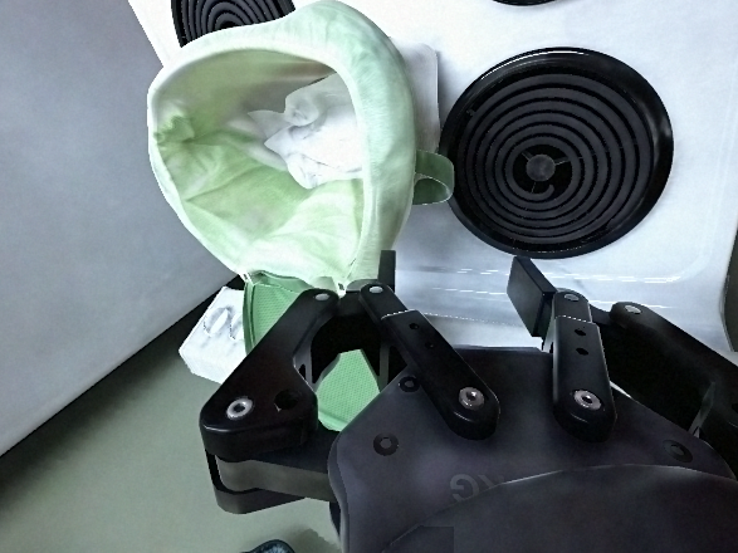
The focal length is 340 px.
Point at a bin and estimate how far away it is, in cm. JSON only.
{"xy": [189, 140], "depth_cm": 34.8}
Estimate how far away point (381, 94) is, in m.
0.206
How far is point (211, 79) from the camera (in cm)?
30.5
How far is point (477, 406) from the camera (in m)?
0.069
